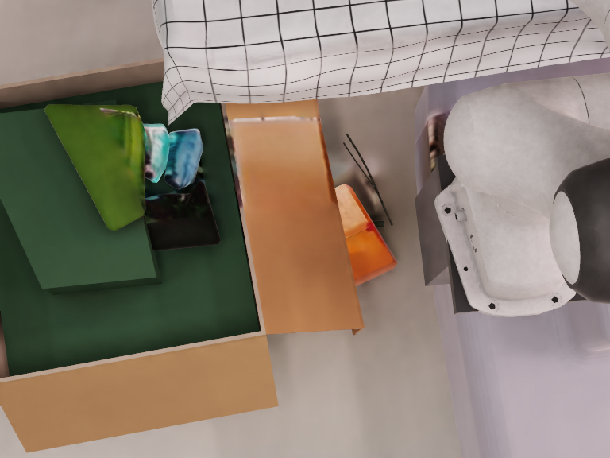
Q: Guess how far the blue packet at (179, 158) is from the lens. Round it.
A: roughly 1.7 m
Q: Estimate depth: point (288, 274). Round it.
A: roughly 1.7 m
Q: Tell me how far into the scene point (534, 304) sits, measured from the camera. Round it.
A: roughly 1.4 m
